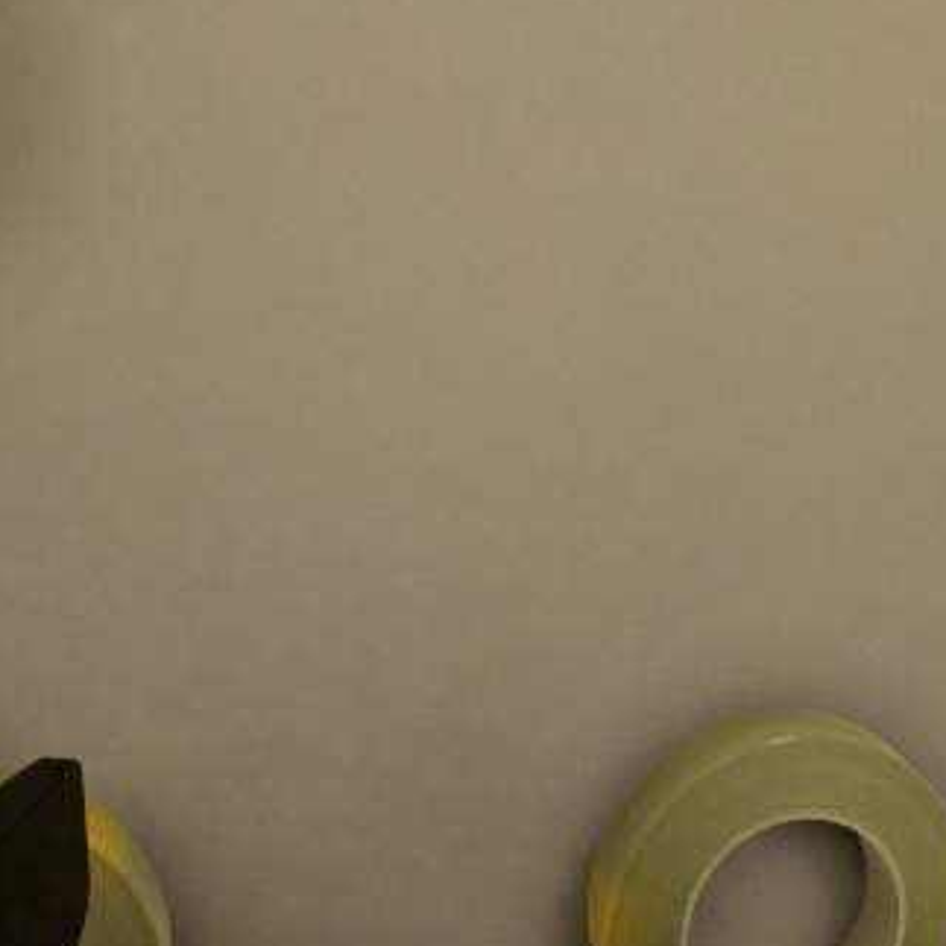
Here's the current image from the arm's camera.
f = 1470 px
[request] I need to point straight at point (853, 27). How much left/right, how much up/down?
[reply] 3.9 cm right; 3.5 cm up
[request] how far to strafe and how far to raise or lower to aim at point (247, 24)
[reply] 3.8 cm left; 4.0 cm up
[request] How far to the left or right of where the gripper is pointing is the tape roll at pixel (780, 751)?
[reply] 2.9 cm right
[request] Along the gripper's pointing direction, how far is the fingertip plane from the tape roll at pixel (780, 751)?
[reply] roughly 6.8 cm
[request] Going 20 cm along the direction the fingers point: short of point (853, 27) still? Return a boolean.
[reply] false
